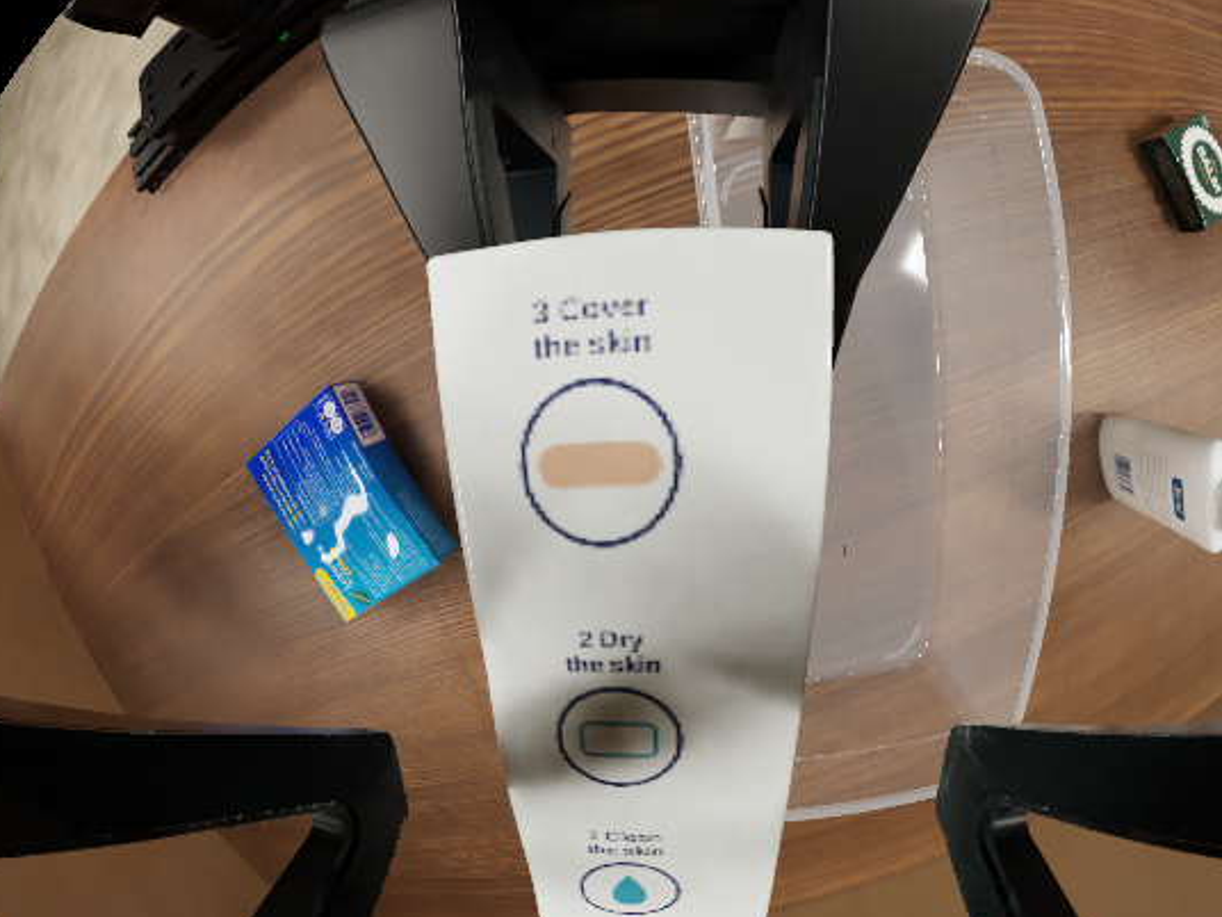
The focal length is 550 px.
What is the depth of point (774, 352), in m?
0.047
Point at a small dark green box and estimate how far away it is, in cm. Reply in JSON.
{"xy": [1200, 190], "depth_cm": 18.3}
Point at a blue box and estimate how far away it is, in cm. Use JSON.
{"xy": [365, 548], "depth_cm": 26.2}
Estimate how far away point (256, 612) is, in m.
0.315
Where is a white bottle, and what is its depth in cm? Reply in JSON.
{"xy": [1168, 455], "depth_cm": 20.4}
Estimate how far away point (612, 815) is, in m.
0.066
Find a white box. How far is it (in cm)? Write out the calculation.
Position in the image: (660, 719)
Opposite edges: (470, 586), (817, 586)
Apparent size = 817 − 470 = 347 px
Actual size ≈ 3.5 cm
Depth = focal length × actual size / apparent size = 550 × 3.5 / 347 = 5.5 cm
